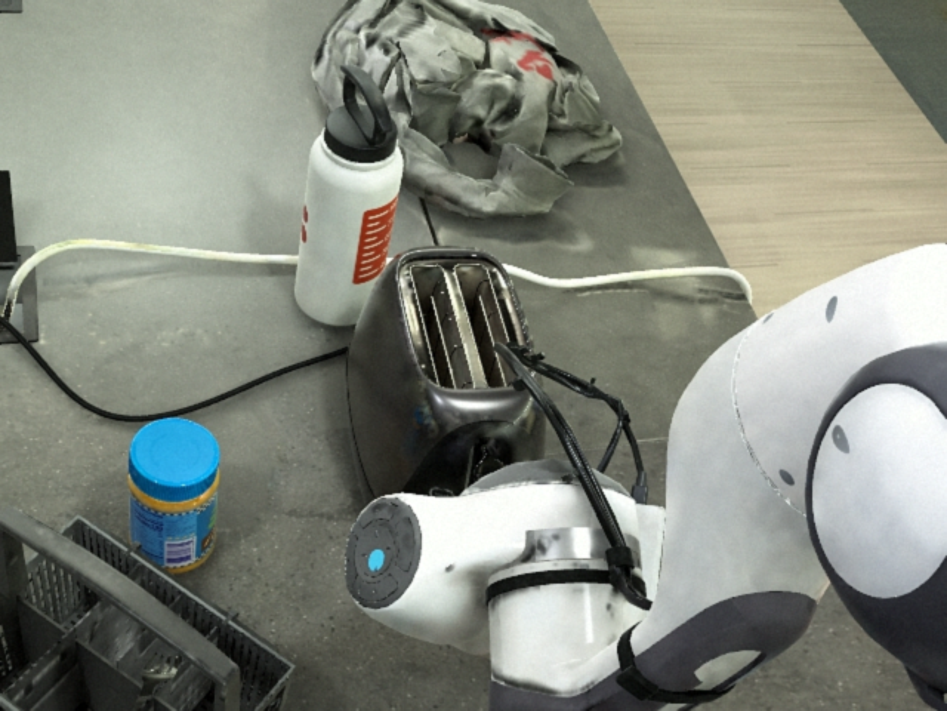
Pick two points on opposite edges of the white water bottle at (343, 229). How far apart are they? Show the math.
Physical span: about 8.9 cm
Opposite edges: (302, 223), (390, 236)
Span in pixels = sqrt((390 - 302)^2 + (236 - 223)^2) = 89 px
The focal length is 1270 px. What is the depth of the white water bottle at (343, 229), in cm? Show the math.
Distance from the camera = focal length * physical span / span in pixels = 1270 * 8.9 / 89 = 127.0 cm
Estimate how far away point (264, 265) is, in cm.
138.6
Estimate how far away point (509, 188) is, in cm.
150.5
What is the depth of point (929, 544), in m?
0.380
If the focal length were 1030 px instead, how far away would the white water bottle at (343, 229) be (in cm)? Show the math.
Distance from the camera = focal length * physical span / span in pixels = 1030 * 8.9 / 89 = 103.0 cm
